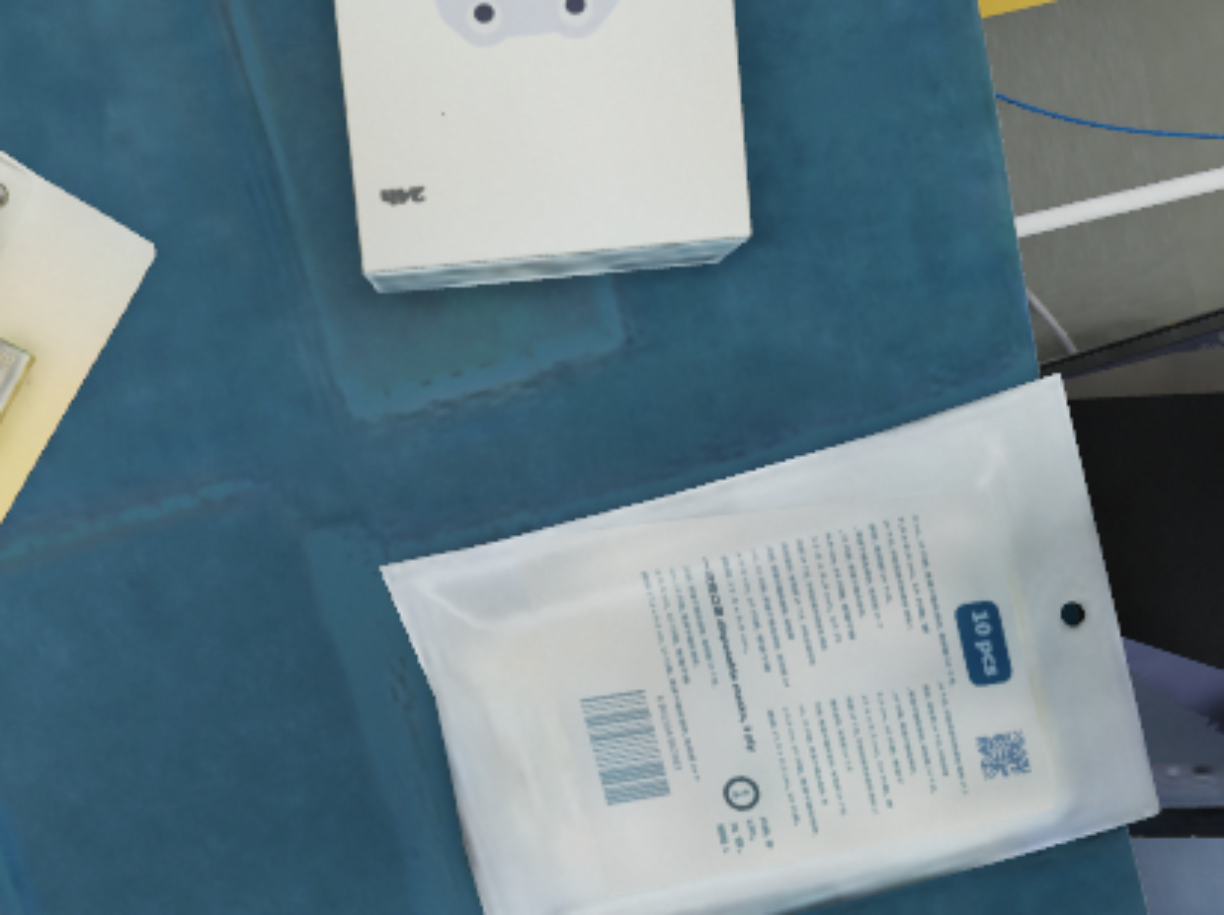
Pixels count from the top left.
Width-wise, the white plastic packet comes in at 16.5 cm.
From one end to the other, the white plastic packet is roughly 25.0 cm.
